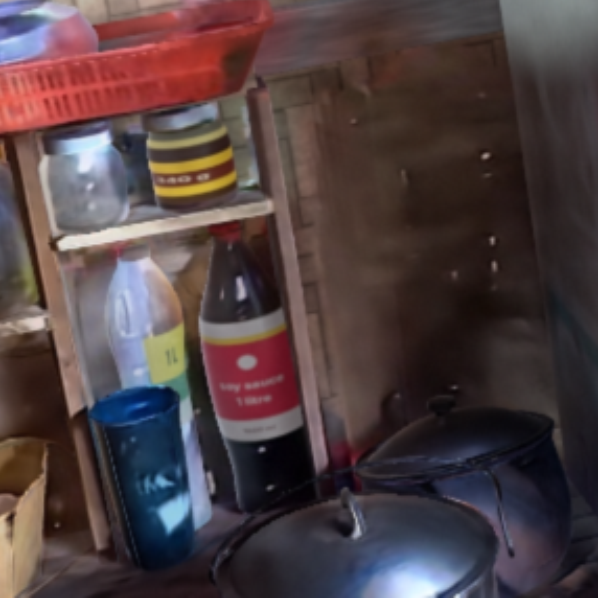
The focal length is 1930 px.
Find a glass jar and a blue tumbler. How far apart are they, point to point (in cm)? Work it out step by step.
Glass jar: at (84, 199), depth ≈ 164.1 cm
Blue tumbler: at (153, 515), depth ≈ 167.1 cm
Gap across the image ≈ 28.0 cm
Depth gap = 167.1 − 164.1 = 3.0 cm
Straight-line distance = √(gap across the image² + depth gap²) = √(28.0² + 3.0²) = 28.2 cm
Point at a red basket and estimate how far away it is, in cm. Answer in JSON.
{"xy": [120, 88], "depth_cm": 156.1}
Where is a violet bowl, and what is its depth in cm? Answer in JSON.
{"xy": [28, 40], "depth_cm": 154.5}
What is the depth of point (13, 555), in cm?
164.1
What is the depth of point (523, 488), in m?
1.598
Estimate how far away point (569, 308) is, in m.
1.665
